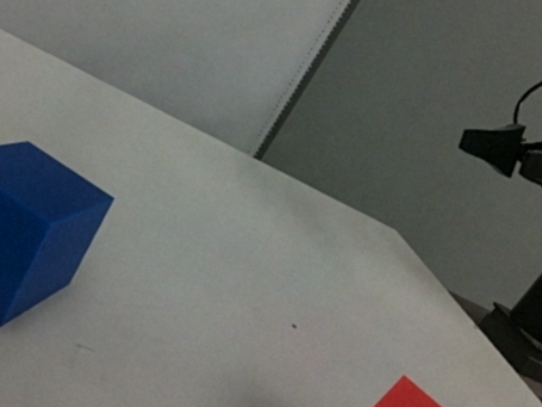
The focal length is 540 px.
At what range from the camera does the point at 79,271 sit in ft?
0.893

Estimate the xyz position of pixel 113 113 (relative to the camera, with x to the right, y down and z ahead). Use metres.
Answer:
(-0.156, -0.089, 0.532)

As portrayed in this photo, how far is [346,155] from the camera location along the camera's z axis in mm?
967

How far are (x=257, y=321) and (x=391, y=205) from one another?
2.418ft

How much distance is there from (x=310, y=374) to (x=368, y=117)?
0.698 meters

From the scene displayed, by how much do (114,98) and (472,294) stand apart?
0.859m

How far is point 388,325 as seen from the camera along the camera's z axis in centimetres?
43.7

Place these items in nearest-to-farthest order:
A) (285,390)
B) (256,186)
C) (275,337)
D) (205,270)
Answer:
(285,390)
(275,337)
(205,270)
(256,186)

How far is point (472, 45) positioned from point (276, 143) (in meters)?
0.373

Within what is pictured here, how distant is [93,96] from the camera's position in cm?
54.8

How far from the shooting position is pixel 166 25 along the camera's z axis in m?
0.745

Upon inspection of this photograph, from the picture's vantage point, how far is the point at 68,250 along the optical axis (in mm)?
230

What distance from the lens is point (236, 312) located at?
323 millimetres

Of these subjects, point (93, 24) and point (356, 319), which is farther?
point (93, 24)

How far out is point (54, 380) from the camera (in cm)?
20.5

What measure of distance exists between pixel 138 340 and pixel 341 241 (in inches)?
13.62

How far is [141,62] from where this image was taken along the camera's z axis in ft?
2.490

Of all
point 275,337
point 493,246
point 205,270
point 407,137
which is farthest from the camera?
point 493,246

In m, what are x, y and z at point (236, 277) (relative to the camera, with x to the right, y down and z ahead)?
(-0.023, 0.049, 0.363)

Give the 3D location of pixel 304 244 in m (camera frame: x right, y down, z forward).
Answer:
(0.030, 0.037, 0.499)

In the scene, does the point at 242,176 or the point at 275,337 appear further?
the point at 242,176

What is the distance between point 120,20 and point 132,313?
0.573 metres
